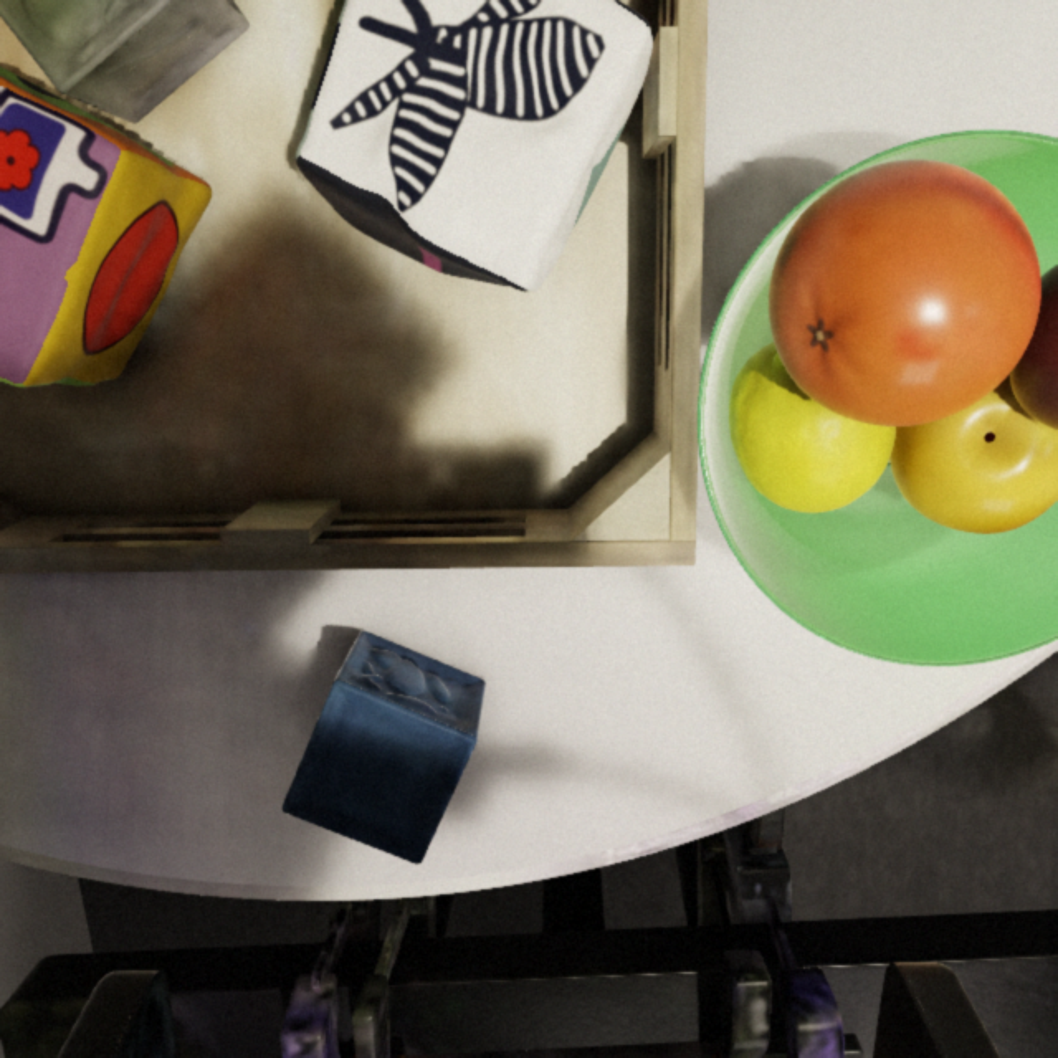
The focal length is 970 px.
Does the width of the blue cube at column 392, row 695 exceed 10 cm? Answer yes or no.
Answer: No.
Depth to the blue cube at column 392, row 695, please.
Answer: 34.2 cm.
